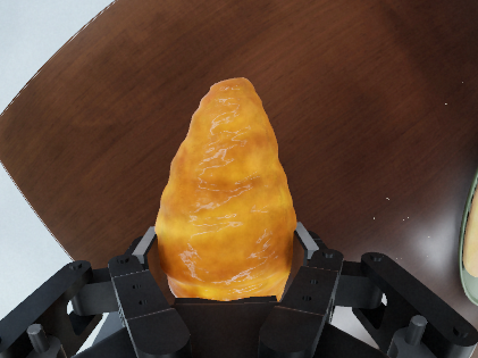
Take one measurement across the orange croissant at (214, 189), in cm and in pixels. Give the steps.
Physical span: about 5.6 cm
Edge pixels: (164, 189), (288, 189)
Apparent span = 288 - 164 = 124 px
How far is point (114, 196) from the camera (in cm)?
26.3
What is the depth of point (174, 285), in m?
0.143
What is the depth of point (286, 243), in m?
0.130
